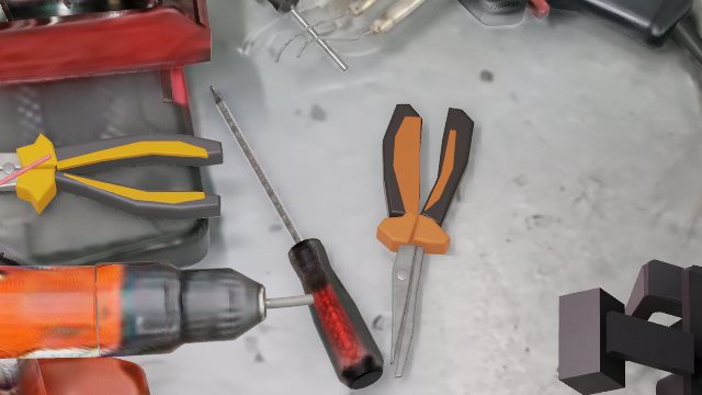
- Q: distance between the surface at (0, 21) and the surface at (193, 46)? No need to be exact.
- The distance is about 12 cm.
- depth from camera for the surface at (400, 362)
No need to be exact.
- It's 159 cm away.
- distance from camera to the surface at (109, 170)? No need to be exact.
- Roughly 160 cm from the viewpoint.
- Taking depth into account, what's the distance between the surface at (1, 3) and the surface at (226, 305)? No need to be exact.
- About 31 cm apart.
